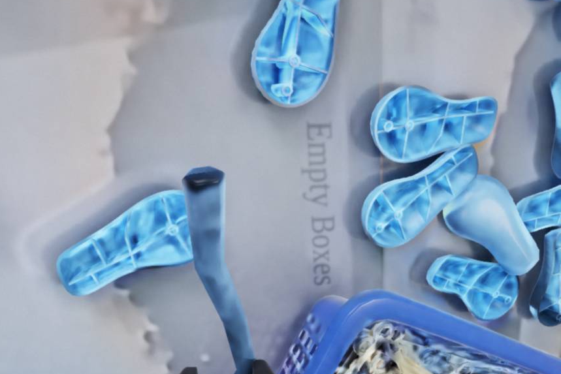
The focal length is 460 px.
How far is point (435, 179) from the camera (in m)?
0.24
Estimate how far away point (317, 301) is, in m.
0.26
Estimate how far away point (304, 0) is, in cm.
20.2
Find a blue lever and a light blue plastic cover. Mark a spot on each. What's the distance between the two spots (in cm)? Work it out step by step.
Blue lever: pixel (196, 185), depth ≈ 6.7 cm
Light blue plastic cover: pixel (403, 117), depth ≈ 22.9 cm
Offset across the image ≈ 10.7 cm
Depth offset = 22.9 - 6.7 = 16.2 cm
Distance = √(offset across the image² + depth offset²) = √(10.7² + 16.2²) = 19.4 cm
